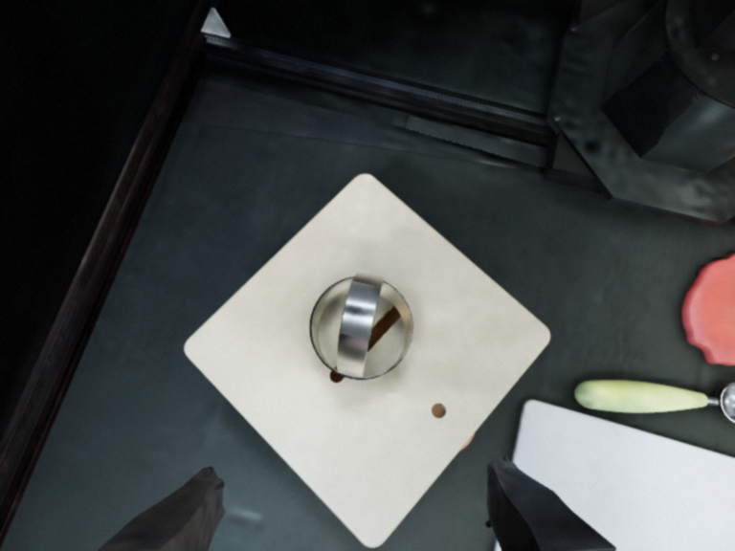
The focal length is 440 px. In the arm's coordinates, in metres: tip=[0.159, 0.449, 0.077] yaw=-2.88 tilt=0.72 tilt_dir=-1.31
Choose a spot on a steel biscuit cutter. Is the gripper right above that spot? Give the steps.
Steel biscuit cutter: pixel (358, 329)
Spot straight below the gripper: (360, 431)
Offset right in the image ≈ 0.000 m
Offset up in the image ≈ 0.043 m
Image right, in the arm's axes = (cos(yaw), sin(yaw)) = (cos(-2.88), sin(-2.88)) = (-0.966, -0.259)
Image up, in the arm's axes = (-sin(yaw), cos(yaw)) = (0.259, -0.966)
Move = offset right × image right + offset up × image up = 0.000 × (-0.966, -0.259) + 0.043 × (0.259, -0.966) = (0.011, -0.042) m
Target = tip + move = (0.159, 0.449) + (0.011, -0.042) = (0.170, 0.407) m
Distance to move = √(0.011² + (-0.042)²) = 0.043 m
Lined up (within 0.02 m)? 0.043 ≥ 0.02, so no
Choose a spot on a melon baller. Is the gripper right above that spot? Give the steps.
Melon baller: pixel (589, 397)
Spot straight below the gripper: (360, 431)
Offset right in the image ≈ 0.170 m
Offset up in the image ≈ 0.015 m
Image right, in the arm's axes = (cos(yaw), sin(yaw)) = (cos(-2.88), sin(-2.88)) = (-0.966, -0.259)
Image up, in the arm's axes = (-sin(yaw), cos(yaw)) = (0.259, -0.966)
Move = offset right × image right + offset up × image up = 0.170 × (-0.966, -0.259) + 0.015 × (0.259, -0.966) = (-0.160, -0.059) m
Target = tip + move = (0.159, 0.449) + (-0.160, -0.059) = (-0.001, 0.390) m
Distance to move = √((-0.160)² + (-0.059)²) = 0.171 m
Lined up (within 0.02 m)? 0.171 ≥ 0.02, so no
